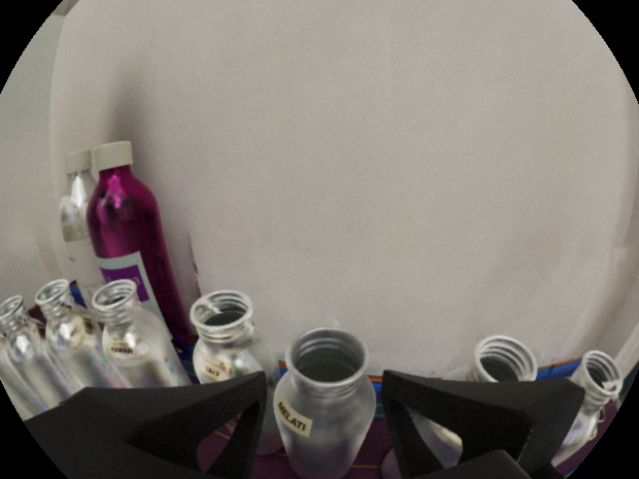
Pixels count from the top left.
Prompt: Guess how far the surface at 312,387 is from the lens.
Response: Close to 7.8cm.

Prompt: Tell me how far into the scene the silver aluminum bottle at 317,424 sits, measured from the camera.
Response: I'd say 8.0cm.

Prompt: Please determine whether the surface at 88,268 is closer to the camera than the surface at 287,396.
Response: no

